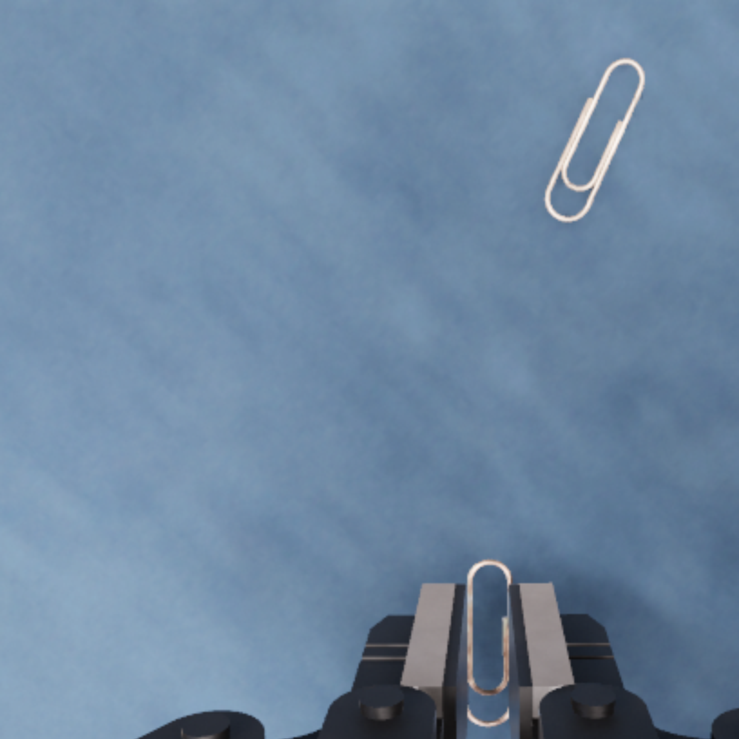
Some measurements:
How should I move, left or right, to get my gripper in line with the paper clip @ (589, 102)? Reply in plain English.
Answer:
Right for the paper clip @ (589, 102).
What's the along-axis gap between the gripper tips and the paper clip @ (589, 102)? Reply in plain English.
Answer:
About 25mm.
